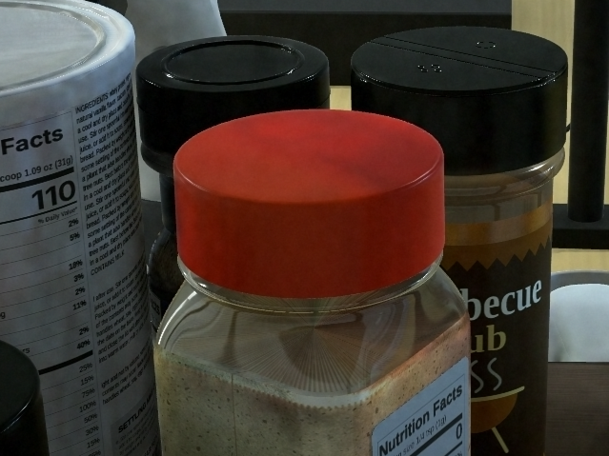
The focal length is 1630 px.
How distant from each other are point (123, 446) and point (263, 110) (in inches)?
4.10

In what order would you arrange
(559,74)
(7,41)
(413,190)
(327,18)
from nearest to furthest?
(413,190)
(559,74)
(7,41)
(327,18)

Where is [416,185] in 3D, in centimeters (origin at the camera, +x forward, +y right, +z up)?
(31.8, 2.2, 0.8)

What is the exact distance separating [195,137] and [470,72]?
0.089 m

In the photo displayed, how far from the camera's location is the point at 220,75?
1.417 feet

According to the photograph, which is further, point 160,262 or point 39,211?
point 160,262

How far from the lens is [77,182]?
1.355ft

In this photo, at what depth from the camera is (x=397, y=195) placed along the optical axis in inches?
12.39

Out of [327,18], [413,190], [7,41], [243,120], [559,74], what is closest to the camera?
[413,190]

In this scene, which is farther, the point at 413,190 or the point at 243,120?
the point at 243,120

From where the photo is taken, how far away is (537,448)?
1.465 ft

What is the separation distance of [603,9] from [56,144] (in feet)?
3.498

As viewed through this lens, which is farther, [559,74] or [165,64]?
[165,64]

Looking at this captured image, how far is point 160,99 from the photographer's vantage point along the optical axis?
0.425 m

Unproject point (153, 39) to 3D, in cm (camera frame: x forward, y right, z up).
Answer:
(107.6, -10.0, 12.5)

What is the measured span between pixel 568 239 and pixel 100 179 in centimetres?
110.0

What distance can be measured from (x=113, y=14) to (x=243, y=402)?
0.160m

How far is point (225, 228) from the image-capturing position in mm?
317

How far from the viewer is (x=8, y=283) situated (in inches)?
16.12

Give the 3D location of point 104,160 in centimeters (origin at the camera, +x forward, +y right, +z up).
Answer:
(42.0, -5.2, 1.7)

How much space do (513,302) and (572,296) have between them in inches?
32.64

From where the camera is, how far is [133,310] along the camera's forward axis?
17.59 inches

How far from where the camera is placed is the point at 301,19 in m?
1.861
